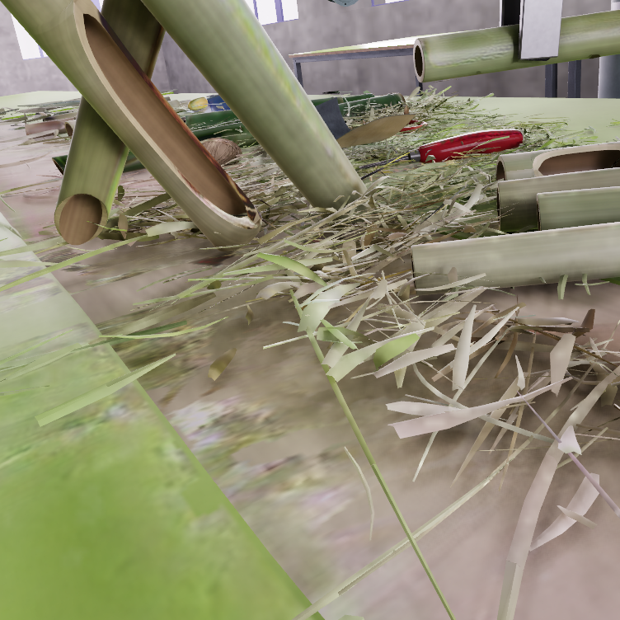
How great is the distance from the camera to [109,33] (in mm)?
328

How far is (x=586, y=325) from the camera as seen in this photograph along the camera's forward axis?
0.886 feet

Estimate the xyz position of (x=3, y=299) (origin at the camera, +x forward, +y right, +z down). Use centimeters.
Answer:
(40.2, -18.4, -0.6)

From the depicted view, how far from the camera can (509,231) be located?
40.5 centimetres

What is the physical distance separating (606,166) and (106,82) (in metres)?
0.33

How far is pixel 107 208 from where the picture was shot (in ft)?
1.34

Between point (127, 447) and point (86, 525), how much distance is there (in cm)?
4.0

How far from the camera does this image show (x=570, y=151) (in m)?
0.45

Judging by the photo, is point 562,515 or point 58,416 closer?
point 562,515

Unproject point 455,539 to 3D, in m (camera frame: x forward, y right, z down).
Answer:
(0.177, 0.038, 0.060)

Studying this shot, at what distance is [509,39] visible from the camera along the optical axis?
0.51 meters

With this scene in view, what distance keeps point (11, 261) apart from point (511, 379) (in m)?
0.29

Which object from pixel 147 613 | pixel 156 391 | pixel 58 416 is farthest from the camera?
pixel 156 391

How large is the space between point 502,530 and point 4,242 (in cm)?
48.1

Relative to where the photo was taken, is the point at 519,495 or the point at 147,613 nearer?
the point at 147,613

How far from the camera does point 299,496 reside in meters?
0.20

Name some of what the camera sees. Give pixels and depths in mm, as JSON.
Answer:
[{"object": "pale green bamboo tube", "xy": [463, 54], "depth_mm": 508}]

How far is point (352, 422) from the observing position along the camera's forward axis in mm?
201
